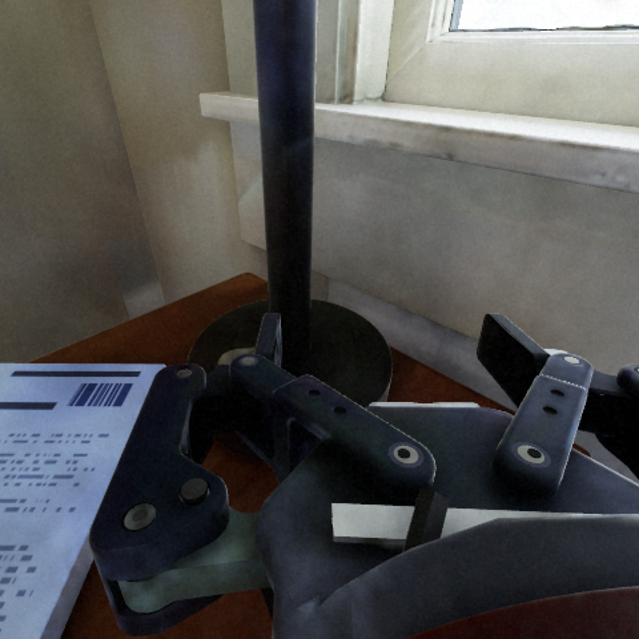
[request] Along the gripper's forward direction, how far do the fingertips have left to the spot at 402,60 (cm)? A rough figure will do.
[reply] about 23cm
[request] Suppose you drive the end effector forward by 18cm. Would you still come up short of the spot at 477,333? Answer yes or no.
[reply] no
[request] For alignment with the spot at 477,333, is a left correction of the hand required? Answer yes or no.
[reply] no
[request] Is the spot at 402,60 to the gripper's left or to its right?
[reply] right
